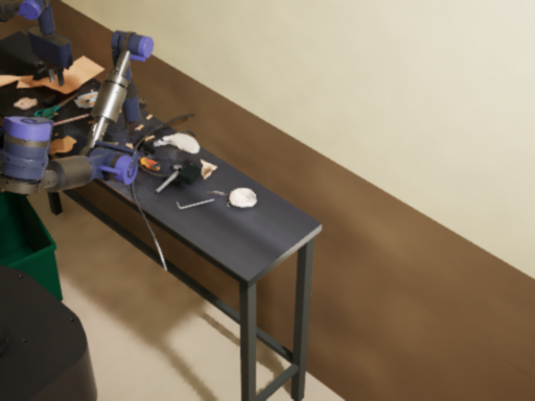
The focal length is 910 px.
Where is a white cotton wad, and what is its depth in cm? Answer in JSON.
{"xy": [247, 197], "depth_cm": 266.8}
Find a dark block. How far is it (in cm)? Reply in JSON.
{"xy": [193, 172], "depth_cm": 273.9}
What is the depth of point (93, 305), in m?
3.55
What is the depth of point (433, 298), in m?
2.59
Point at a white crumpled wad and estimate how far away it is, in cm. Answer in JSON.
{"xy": [186, 141], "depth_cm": 286.7}
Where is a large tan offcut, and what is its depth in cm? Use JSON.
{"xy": [29, 84], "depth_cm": 309.9}
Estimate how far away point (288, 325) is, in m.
3.25
